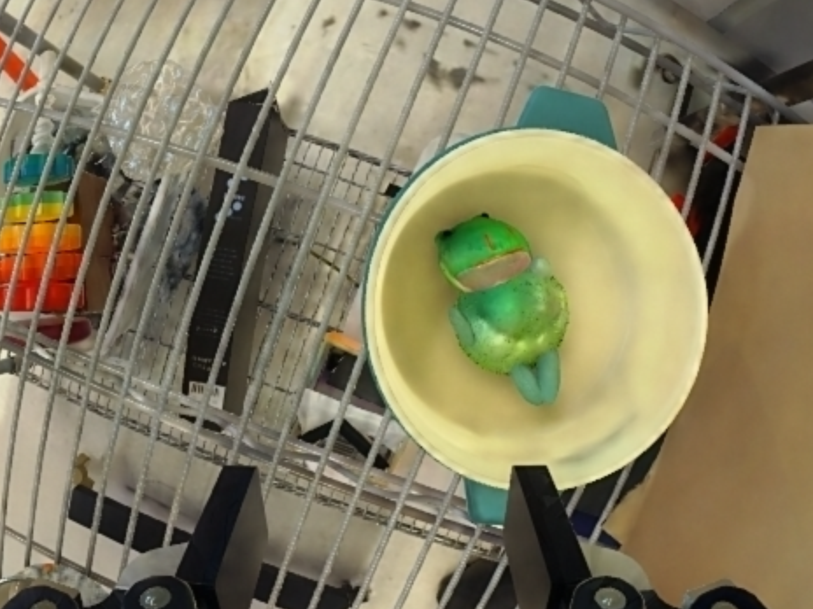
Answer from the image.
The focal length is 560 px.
What is the lateral distance, with direction, from the gripper tips to the green frog toy at (x=510, y=310)? -> right: 4.7 cm
What is the lateral distance, with direction, from the gripper tips to point (x=533, y=342)? -> right: 5.6 cm
would 20 cm of forward travel leave the gripper short of the green frog toy at (x=510, y=310)
Return a boolean. -> false
